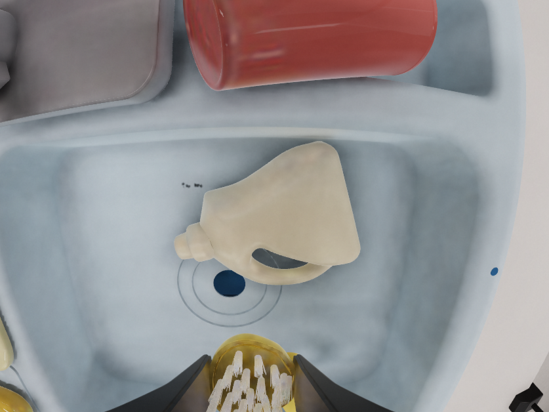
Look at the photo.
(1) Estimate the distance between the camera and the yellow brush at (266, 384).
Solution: Approx. 102 mm
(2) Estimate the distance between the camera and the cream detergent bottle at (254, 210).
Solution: Approx. 128 mm
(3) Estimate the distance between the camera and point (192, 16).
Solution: Approx. 62 mm
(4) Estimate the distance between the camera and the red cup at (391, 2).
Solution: Approx. 57 mm
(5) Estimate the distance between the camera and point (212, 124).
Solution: Approx. 88 mm
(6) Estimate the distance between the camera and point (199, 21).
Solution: Approx. 59 mm
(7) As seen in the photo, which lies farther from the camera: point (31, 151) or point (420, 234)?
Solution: Point (420, 234)
